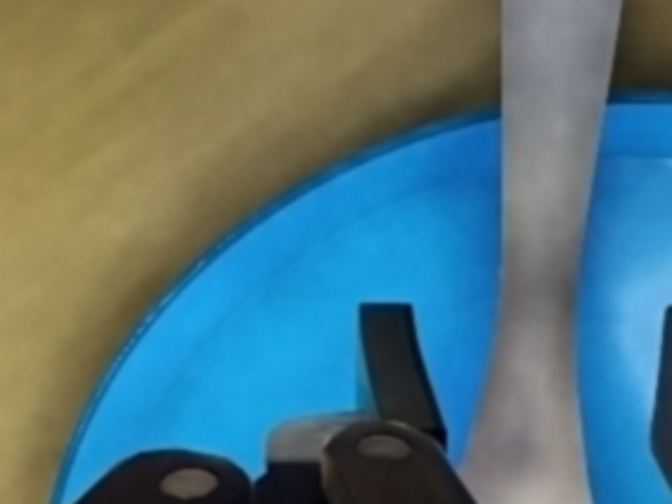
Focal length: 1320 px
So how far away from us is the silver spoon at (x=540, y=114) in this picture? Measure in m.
0.177m
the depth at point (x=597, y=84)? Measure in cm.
17.5cm
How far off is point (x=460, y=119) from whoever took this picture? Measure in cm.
18.1cm
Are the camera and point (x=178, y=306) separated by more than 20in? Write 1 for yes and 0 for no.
0
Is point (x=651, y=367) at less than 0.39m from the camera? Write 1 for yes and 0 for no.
1
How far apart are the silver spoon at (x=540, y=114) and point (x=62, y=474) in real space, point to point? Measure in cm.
8.8cm
